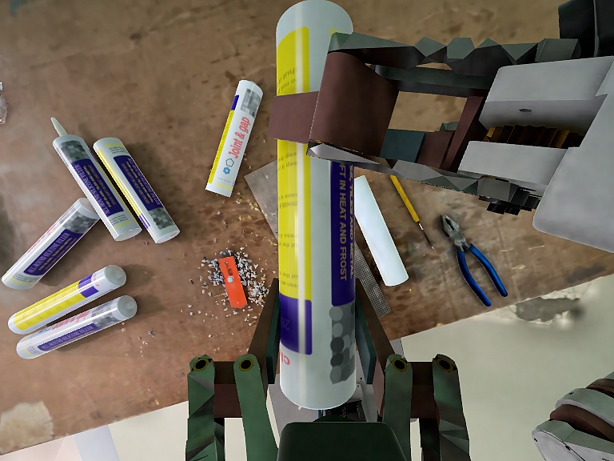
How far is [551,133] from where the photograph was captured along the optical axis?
0.056 meters

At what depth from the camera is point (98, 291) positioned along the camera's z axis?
45.5cm

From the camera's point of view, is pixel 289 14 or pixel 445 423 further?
pixel 289 14

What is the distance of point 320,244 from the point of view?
0.405 ft

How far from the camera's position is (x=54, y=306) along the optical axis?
1.478 feet

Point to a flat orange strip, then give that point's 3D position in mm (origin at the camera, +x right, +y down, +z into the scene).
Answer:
[227, 270], at (-164, 82, 483)

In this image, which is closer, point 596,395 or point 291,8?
point 291,8

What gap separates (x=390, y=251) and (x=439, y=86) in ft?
1.314

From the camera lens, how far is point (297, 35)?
0.124m

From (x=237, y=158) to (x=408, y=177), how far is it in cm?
44.0

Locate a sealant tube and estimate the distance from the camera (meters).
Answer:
(241, 134), 0.443 meters

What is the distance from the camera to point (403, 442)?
0.071m

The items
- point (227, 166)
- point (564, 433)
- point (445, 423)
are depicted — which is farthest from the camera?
point (227, 166)

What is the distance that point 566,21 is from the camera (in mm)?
63

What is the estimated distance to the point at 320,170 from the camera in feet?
0.404

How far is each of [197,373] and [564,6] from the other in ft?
0.545

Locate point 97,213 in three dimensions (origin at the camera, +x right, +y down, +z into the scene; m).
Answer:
(-0.403, -0.033, 0.451)

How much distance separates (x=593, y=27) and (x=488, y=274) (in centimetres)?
53.6

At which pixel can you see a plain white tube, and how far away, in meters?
(389, 270), 0.445 meters

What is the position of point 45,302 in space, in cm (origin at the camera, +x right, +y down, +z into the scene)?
(-50.7, 14.0, 45.3)
